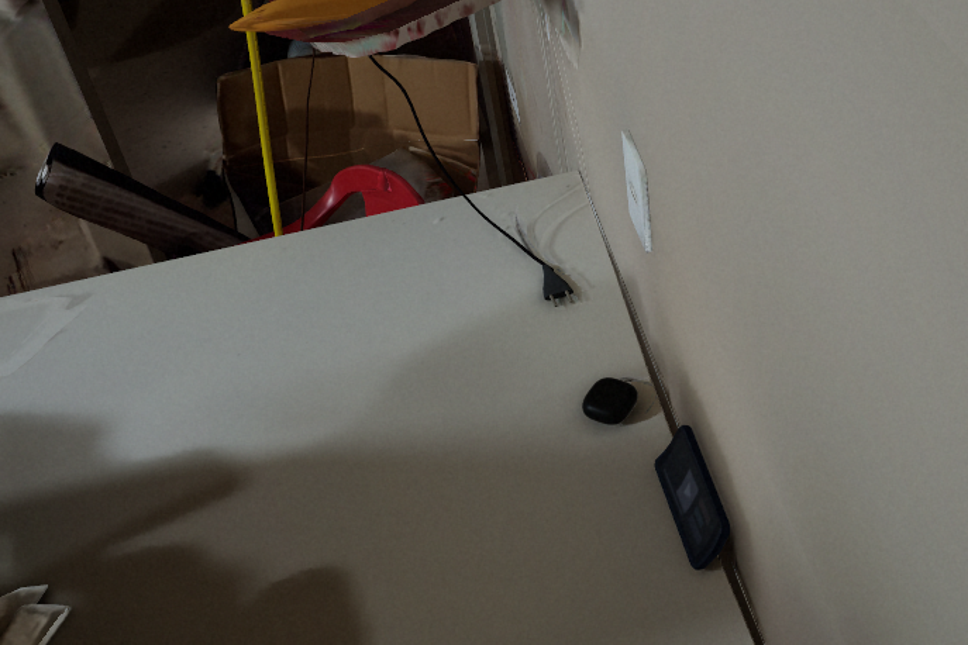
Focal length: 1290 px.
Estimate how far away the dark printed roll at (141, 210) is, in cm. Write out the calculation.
Real span ≈ 10.2 cm
Endpoints: (129, 236), (152, 188)
Span in pixels = √((152 - 129)² + (236 - 188)²) = 53 px
Depth = focal length · real span / span in pixels = 1290 · 10.2 / 53 = 248.3 cm
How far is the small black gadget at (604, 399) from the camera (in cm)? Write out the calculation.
Real span ≈ 5.3 cm
Endpoints: (586, 393), (632, 408)
Span in pixels = √((632 - 586)² + (408 - 393)²) = 48 px
Depth = focal length · real span / span in pixels = 1290 · 5.3 / 48 = 142.4 cm
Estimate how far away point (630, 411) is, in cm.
138.5
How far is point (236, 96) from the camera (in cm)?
267.3
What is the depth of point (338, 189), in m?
2.16
